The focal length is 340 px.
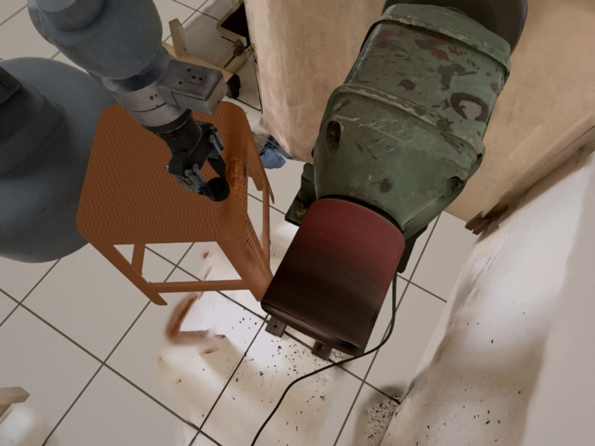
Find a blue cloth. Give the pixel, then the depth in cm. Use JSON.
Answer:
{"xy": [268, 161], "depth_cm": 113.1}

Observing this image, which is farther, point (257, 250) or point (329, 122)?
point (257, 250)

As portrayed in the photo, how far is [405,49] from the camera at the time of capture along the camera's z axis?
253 mm

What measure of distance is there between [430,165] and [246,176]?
0.455m

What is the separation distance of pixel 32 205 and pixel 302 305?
2.860 feet

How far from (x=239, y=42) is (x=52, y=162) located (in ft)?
2.613

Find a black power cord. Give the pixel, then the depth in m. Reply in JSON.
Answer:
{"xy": [380, 345], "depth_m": 0.824}

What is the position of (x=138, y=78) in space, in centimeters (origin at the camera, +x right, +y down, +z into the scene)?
(-16.4, -14.9, 34.9)

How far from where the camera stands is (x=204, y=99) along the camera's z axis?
13.19 inches

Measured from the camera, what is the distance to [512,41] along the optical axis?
321 millimetres

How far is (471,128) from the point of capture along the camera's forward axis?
0.765 ft

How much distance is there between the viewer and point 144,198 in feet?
1.916

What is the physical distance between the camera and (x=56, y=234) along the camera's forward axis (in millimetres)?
855

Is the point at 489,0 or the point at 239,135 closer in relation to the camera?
the point at 489,0

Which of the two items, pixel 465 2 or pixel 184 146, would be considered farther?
pixel 184 146

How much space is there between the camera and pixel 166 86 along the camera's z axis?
0.340 meters

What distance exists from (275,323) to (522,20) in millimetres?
846

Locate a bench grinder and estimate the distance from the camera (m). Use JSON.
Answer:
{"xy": [390, 166], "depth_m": 0.228}

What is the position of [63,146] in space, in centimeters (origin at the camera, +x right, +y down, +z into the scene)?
(-59.4, -19.4, 85.6)

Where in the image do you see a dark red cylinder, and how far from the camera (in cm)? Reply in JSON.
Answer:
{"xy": [325, 304], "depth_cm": 20.6}

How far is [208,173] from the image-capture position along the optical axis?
60.6cm
